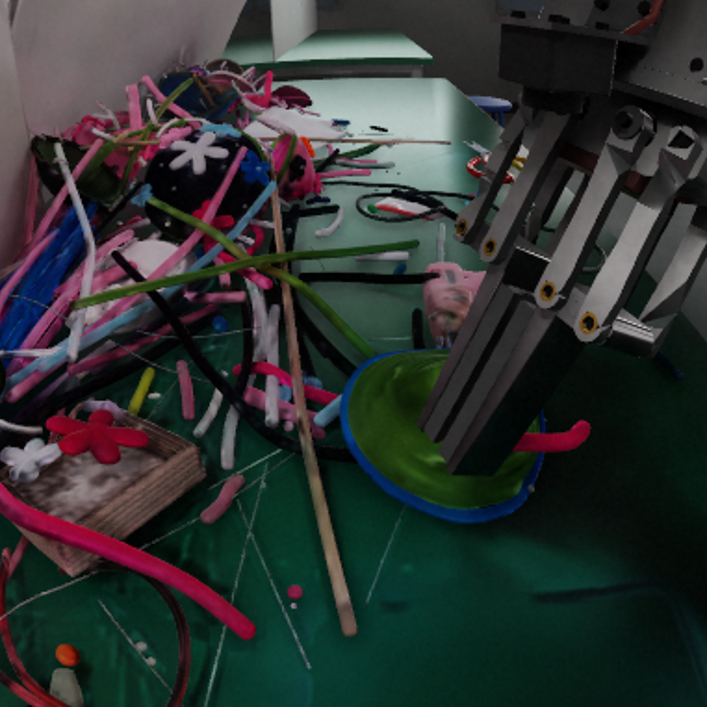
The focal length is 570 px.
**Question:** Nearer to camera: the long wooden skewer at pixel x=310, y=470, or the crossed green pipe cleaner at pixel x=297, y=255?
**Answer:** the long wooden skewer

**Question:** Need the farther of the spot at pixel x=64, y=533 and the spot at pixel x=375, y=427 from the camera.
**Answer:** the spot at pixel x=375, y=427

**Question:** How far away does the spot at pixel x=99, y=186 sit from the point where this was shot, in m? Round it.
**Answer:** 0.56 m

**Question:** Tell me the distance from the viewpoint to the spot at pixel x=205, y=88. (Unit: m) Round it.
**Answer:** 0.92 m

